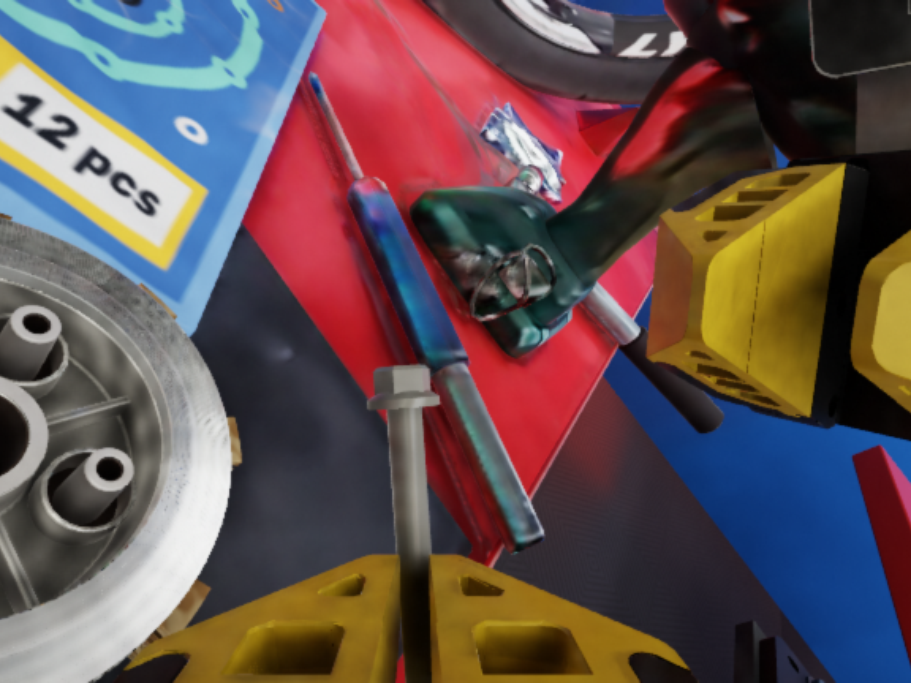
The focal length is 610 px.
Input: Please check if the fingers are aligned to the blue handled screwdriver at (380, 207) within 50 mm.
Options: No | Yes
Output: Yes
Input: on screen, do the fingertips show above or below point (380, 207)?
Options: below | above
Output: below
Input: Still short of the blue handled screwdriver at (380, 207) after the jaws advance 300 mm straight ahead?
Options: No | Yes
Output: No
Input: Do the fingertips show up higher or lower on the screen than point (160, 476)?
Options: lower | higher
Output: lower
